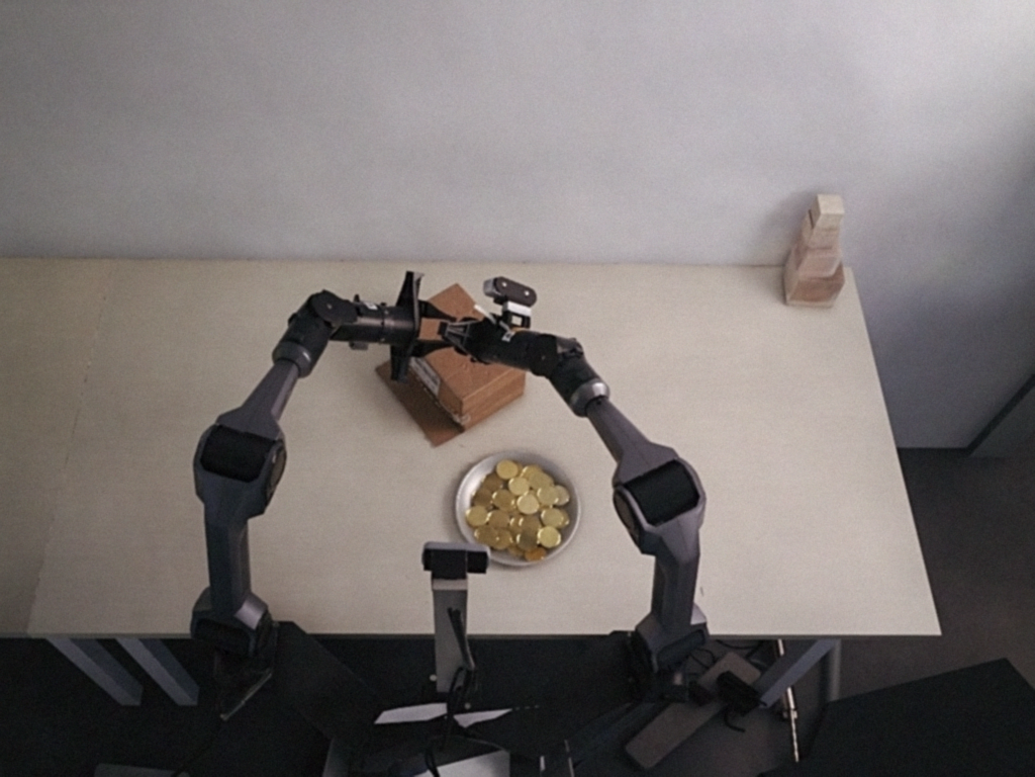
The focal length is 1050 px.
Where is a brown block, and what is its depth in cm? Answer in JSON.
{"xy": [811, 260], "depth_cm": 182.1}
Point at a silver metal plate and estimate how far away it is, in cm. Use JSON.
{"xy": [559, 473], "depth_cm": 172.6}
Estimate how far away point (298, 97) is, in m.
1.59
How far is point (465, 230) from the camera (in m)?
1.87
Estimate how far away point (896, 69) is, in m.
1.56
